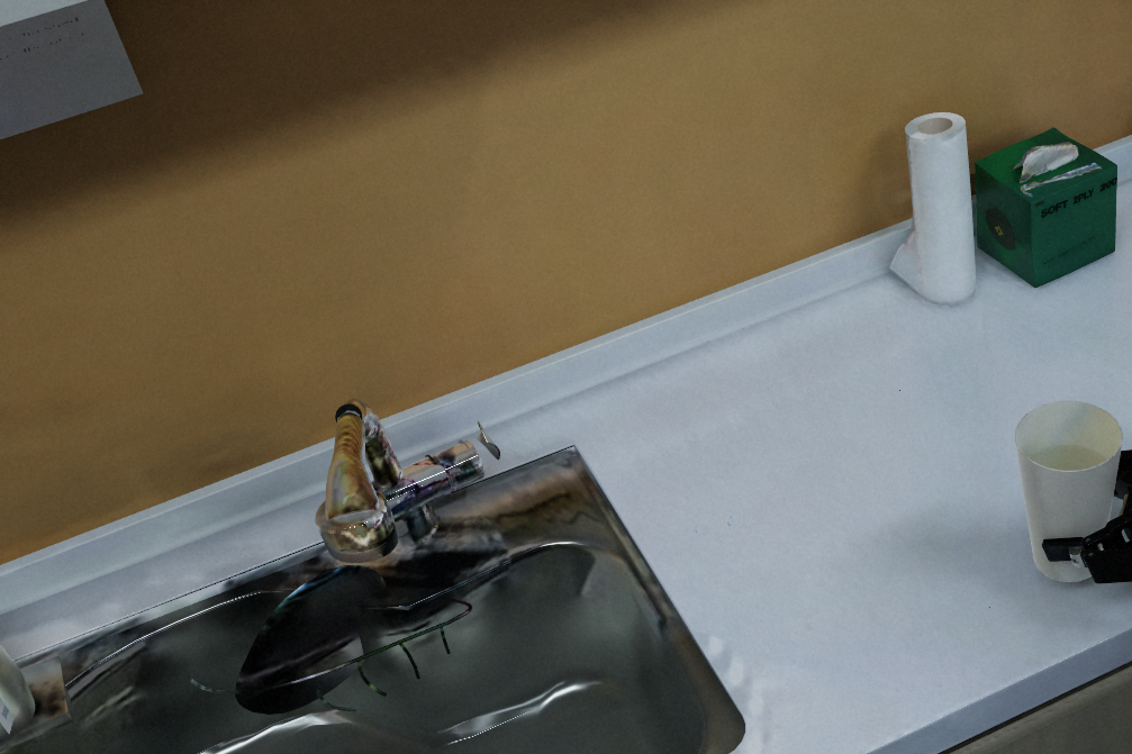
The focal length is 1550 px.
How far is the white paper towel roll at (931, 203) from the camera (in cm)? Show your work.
Real span: about 21.8 cm
Endpoints: (931, 113), (931, 303)
Span in the image = 303 - 113 = 190 px
Depth = focal length * real span / span in the image = 1550 * 21.8 / 190 = 177.8 cm
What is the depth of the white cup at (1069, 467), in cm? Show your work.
Real span: about 16.0 cm
Endpoints: (1069, 401), (1069, 581)
Span in the image = 581 - 401 = 180 px
Depth = focal length * real span / span in the image = 1550 * 16.0 / 180 = 137.8 cm
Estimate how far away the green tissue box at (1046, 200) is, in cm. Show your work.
Real span: about 17.8 cm
Endpoints: (1045, 131), (1048, 283)
Span in the image = sqrt((1048 - 1045)^2 + (283 - 131)^2) = 152 px
Depth = focal length * real span / span in the image = 1550 * 17.8 / 152 = 181.5 cm
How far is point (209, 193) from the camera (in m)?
1.444
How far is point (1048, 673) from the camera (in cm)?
133.5
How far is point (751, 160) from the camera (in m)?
1.682
